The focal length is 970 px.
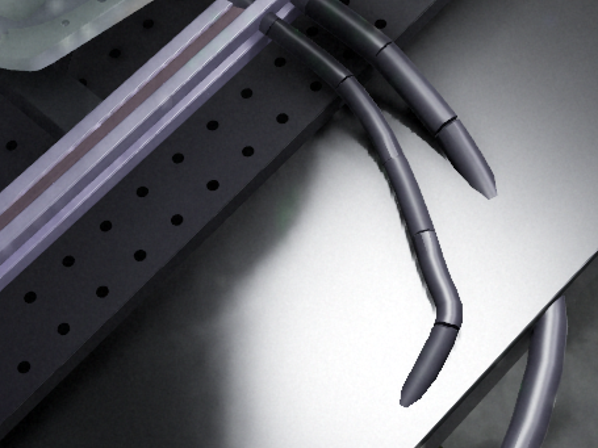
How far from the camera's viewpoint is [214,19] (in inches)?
19.55

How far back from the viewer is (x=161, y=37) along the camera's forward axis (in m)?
0.53

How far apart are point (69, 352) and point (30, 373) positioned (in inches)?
0.78

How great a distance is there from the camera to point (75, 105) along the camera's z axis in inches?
18.91

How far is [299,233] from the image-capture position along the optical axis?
481mm

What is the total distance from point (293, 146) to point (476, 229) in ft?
0.33

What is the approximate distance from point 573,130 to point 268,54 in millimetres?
159

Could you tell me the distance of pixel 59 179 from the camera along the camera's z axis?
45.8 centimetres

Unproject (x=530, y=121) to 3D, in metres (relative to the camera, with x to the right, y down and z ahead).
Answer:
(0.115, -0.051, 0.500)

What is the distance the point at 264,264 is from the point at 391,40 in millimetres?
130

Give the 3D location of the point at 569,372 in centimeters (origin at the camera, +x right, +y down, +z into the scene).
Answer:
(41.4, 22.8, 151.9)

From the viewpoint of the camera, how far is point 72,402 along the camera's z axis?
449 millimetres

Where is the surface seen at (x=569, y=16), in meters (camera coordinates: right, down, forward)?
(0.142, -0.109, 0.529)

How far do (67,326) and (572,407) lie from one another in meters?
1.19

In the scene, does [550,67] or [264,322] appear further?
[550,67]

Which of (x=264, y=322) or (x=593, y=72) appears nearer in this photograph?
(x=264, y=322)

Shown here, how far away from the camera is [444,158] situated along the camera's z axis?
0.49 meters

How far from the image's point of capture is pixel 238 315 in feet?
1.52

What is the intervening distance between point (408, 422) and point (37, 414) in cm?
17.2

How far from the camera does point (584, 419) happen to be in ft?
4.86
